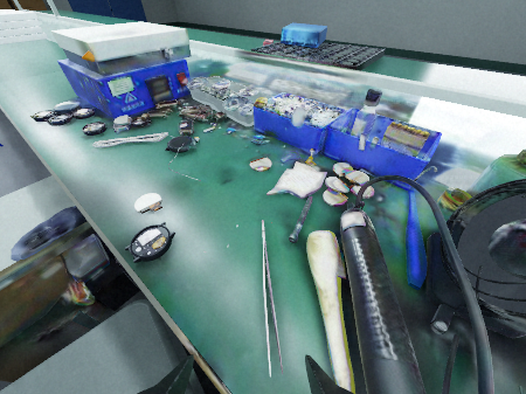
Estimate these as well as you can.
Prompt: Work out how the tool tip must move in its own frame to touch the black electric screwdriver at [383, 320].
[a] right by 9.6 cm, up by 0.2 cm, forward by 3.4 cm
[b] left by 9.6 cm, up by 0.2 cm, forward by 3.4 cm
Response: [a]

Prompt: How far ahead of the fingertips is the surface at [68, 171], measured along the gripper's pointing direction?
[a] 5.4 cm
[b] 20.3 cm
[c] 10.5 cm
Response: [b]

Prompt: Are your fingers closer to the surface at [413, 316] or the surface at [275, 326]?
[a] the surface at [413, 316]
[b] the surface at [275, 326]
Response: [b]

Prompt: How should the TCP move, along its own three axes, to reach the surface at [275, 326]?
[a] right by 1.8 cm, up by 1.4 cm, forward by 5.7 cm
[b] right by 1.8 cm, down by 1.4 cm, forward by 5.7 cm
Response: [b]

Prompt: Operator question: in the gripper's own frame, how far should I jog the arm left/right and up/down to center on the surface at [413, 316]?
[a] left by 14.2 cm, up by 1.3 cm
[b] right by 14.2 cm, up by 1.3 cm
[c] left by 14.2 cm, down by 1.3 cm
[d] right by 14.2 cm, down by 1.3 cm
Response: [d]

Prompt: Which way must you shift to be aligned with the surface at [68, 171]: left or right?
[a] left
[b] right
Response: [a]

